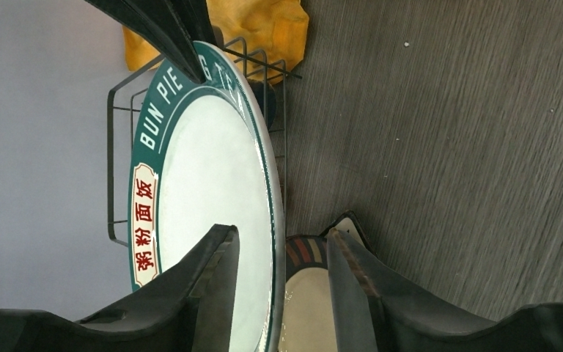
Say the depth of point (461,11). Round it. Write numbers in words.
Thirty-four centimetres
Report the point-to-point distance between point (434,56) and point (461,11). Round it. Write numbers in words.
Four centimetres
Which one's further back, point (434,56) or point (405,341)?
Point (434,56)
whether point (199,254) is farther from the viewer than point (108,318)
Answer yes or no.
Yes
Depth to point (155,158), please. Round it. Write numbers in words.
Thirty centimetres
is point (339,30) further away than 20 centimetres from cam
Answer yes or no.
Yes
